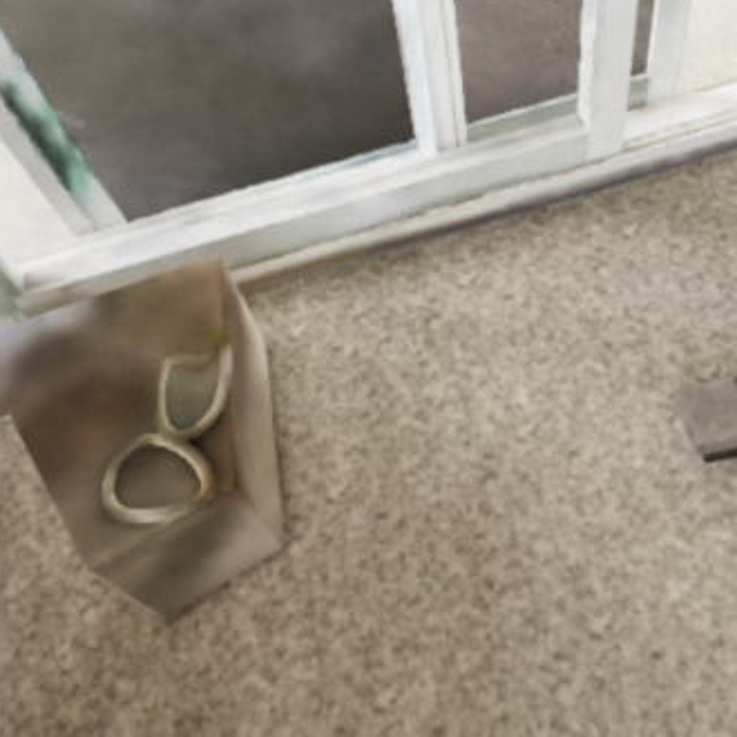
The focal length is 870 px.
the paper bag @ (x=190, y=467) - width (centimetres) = 29.4
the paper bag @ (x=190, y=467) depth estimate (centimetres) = 88.0
